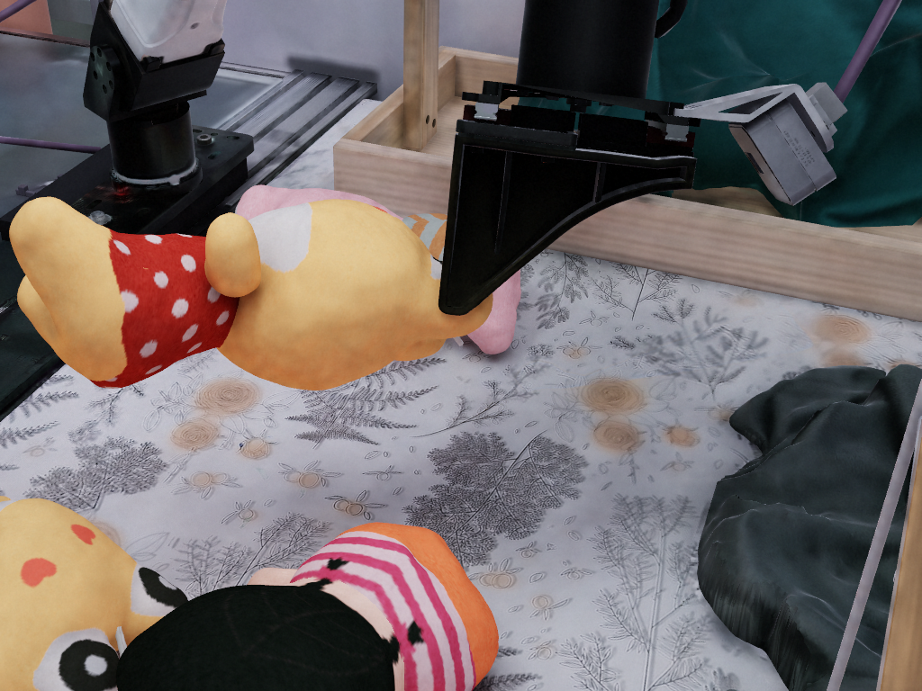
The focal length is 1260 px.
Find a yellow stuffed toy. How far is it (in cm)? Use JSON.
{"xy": [110, 298], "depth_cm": 50.6}
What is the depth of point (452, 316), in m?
0.56
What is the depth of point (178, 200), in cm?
94.9
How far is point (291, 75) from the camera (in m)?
1.24
